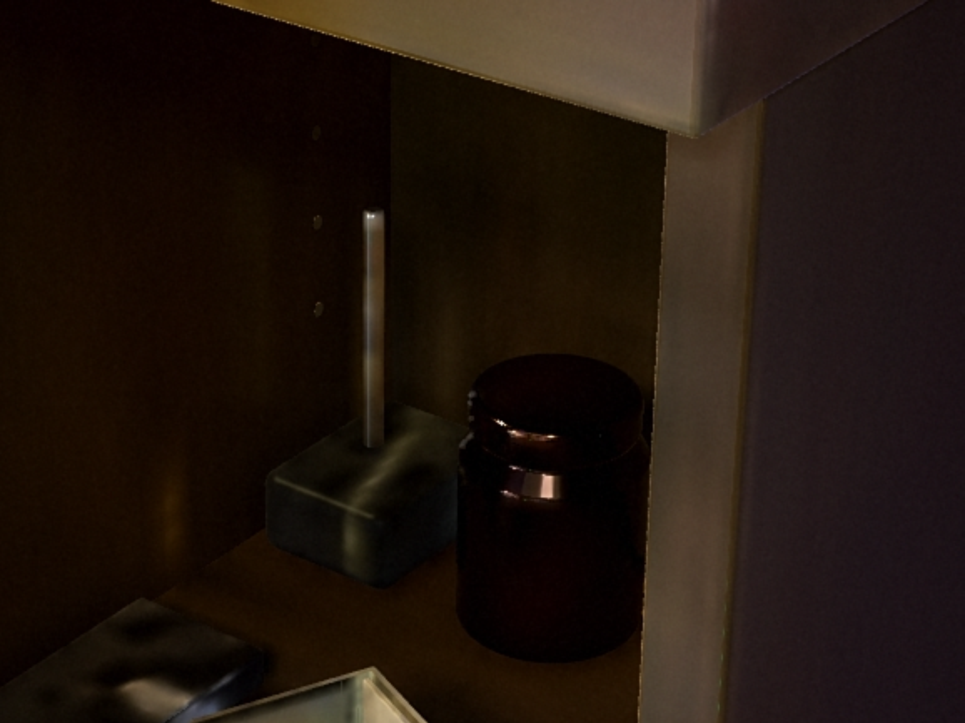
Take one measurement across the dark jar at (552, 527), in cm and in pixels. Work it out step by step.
Physical size ≈ 9.7 cm
Opposite edges: (550, 662), (556, 352)
Size in pixels = √((556 - 550)² + (662 - 352)²) = 310 px
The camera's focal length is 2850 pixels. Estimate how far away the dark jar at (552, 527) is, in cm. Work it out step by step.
Depth = focal length × physical size / size in pixels = 2850 × 9.7 / 310 = 89.2 cm
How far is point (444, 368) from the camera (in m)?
0.978
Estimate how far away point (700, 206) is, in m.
0.413
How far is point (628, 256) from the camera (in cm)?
91.0
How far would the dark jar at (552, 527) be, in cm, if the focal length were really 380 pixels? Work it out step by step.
Depth = focal length × physical size / size in pixels = 380 × 9.7 / 310 = 11.9 cm
